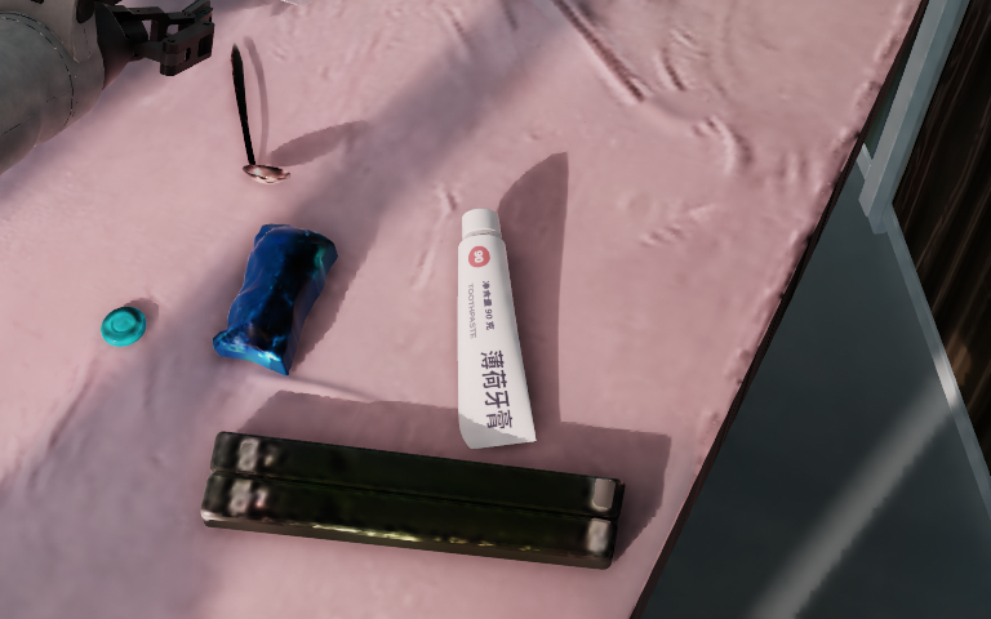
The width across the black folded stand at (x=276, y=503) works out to 0.2 ft.
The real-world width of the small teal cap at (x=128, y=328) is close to 0.1 ft.
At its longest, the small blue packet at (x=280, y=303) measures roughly 0.3 ft.
